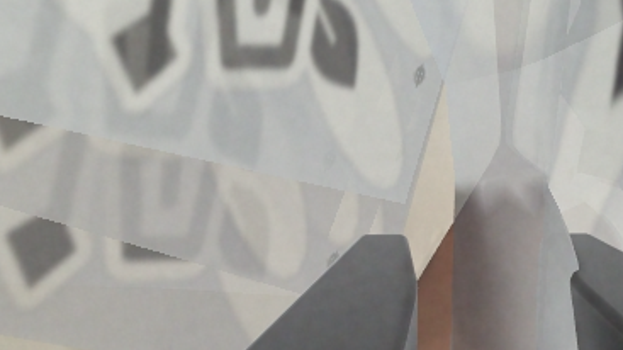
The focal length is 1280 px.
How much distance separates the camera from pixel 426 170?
0.273m

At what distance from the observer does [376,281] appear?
97 mm

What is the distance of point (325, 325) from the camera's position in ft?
0.287

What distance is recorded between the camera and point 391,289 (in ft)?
0.312

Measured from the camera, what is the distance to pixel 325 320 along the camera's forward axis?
8.9cm

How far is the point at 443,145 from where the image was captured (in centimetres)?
27.5

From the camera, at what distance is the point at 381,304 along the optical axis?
9.2 centimetres

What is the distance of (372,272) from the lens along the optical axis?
0.099 m

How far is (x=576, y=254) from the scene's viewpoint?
10.4 centimetres

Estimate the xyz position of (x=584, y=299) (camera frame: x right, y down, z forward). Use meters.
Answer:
(0.020, 0.009, 0.095)

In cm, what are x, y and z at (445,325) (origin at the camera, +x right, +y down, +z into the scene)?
(3.1, 3.5, 30.0)
